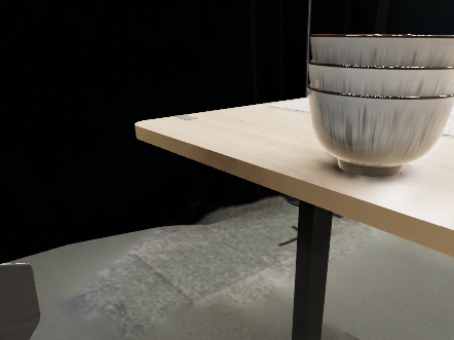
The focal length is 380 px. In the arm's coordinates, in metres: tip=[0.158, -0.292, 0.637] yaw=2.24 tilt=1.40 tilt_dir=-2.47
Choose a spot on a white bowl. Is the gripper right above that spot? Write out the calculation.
White bowl: pixel (352, 49)
Going straight down, the gripper lands: below the image
Error right in the image ~ 0.061 m
Error up in the image ~ 0.206 m
Image right, in the arm's axes = (cos(yaw), sin(yaw)) = (cos(2.24), sin(2.24)) = (-0.620, 0.784)
Image up, in the arm's axes = (-sin(yaw), cos(yaw)) = (-0.784, -0.620)
Move = error right * image right + error up * image up = 0.061 * (-0.620, 0.784) + 0.206 * (-0.784, -0.620) = (-0.199, -0.080) m
New position = tip + move = (0.158, -0.292) + (-0.199, -0.080) = (-0.041, -0.372) m
Length of the move = sqrt((-0.199)**2 + (-0.080)**2) = 0.214 m
Lined up (within 0.02 m)? 0.214 >= 0.02, so no
